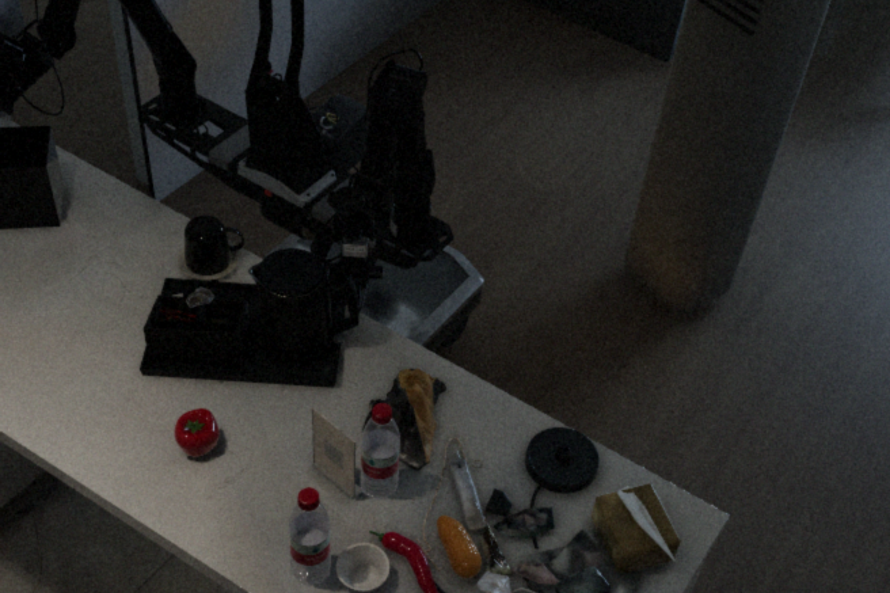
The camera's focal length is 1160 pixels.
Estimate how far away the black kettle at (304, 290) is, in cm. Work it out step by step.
True size ≈ 21.3 cm
Edge pixels: (298, 248), (314, 360)
Apparent size = √((314 - 298)² + (360 - 248)²) = 113 px
Distance = focal length × true size / apparent size = 1160 × 21.3 / 113 = 218.7 cm
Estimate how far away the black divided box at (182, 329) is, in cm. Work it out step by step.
True size ≈ 18.3 cm
Edge pixels: (144, 327), (246, 334)
Apparent size = √((246 - 144)² + (334 - 327)²) = 102 px
Distance = focal length × true size / apparent size = 1160 × 18.3 / 102 = 208.1 cm
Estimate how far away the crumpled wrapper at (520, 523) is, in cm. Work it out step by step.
True size ≈ 10.1 cm
Edge pixels: (494, 526), (553, 520)
Apparent size = √((553 - 494)² + (526 - 520)²) = 59 px
Distance = focal length × true size / apparent size = 1160 × 10.1 / 59 = 198.6 cm
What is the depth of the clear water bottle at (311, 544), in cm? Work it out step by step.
True size ≈ 6.1 cm
Edge pixels: (290, 544), (330, 544)
Apparent size = 330 - 290 = 40 px
Distance = focal length × true size / apparent size = 1160 × 6.1 / 40 = 176.9 cm
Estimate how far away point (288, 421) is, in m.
2.057
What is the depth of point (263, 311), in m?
2.070
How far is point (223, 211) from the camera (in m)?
3.644
